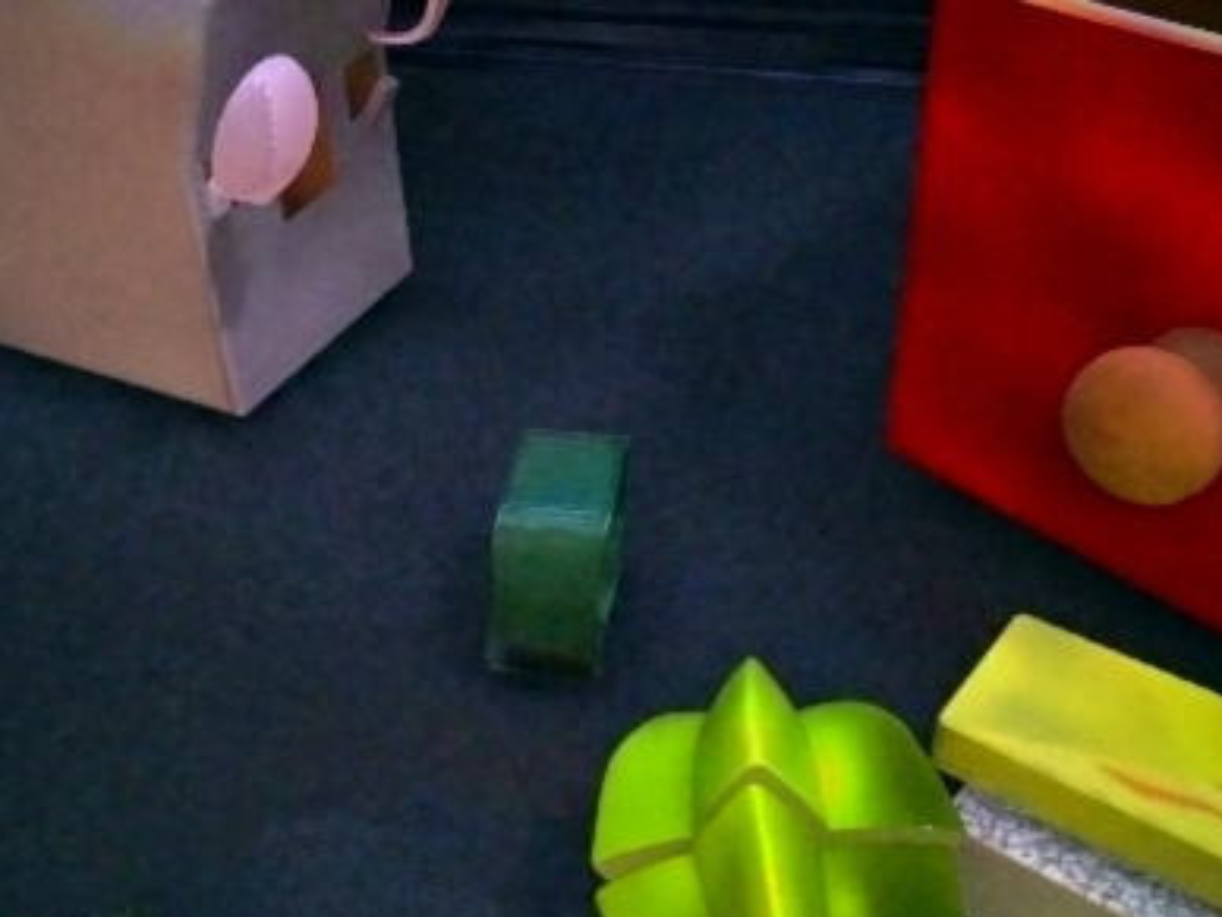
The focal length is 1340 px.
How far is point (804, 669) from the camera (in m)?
0.246
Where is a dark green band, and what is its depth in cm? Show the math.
Pixel: (568, 477)
Edges: (542, 673), (569, 432)
Apparent span = √((569 - 542)² + (673 - 432)²) = 243 px
True span ≈ 4.5 cm
Distance from the camera = focal length · true span / apparent span = 1340 · 4.5 / 243 = 24.8 cm
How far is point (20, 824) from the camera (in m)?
0.239
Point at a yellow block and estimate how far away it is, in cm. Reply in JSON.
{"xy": [1122, 776], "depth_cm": 18.2}
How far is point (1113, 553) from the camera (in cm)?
23.9
